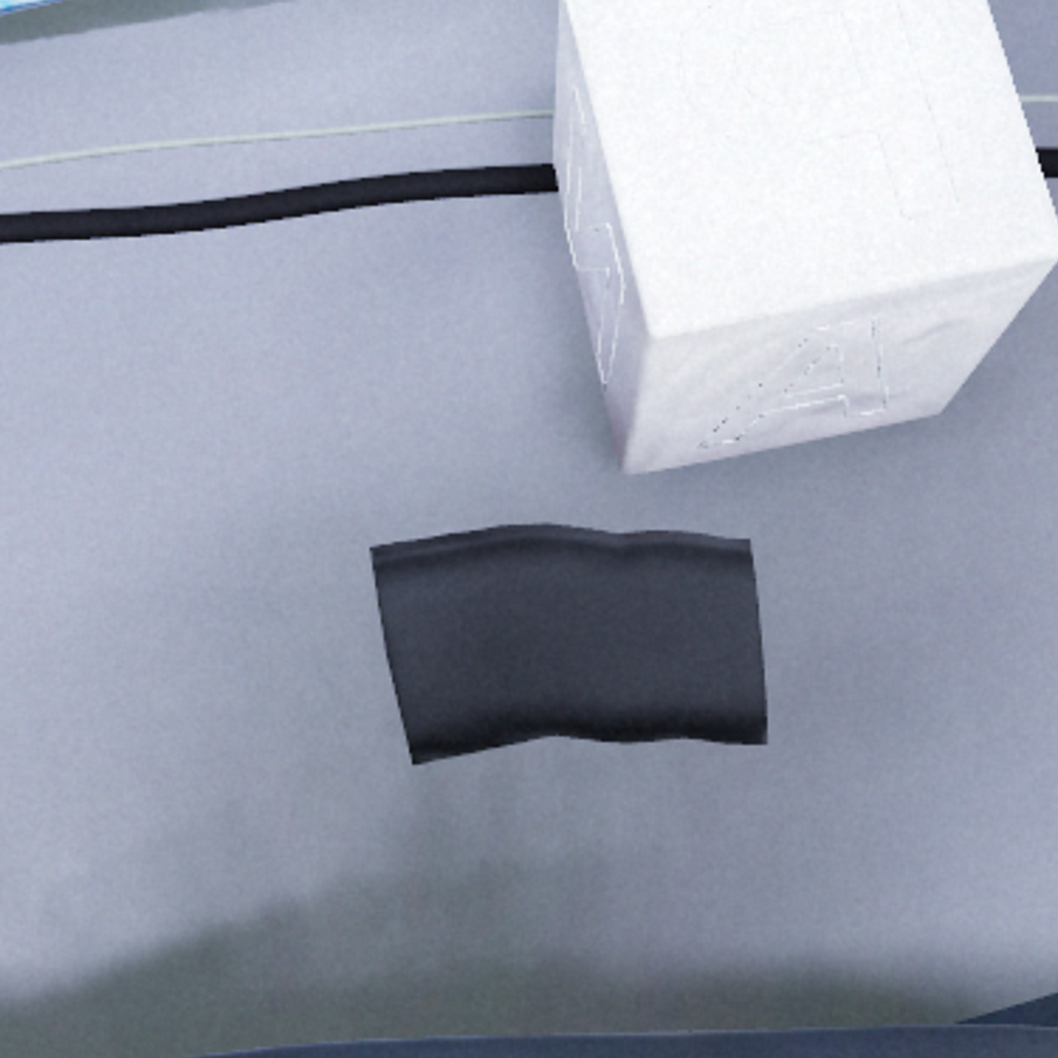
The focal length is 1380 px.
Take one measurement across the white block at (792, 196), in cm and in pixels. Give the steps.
Real span ≈ 6.5 cm
Endpoints: (569, 241), (1035, 148)
Span in pixels = √((1035 - 569)² + (241 - 148)²) = 475 px
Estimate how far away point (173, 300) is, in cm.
20.9
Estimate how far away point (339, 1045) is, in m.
0.145
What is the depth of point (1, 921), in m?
0.190
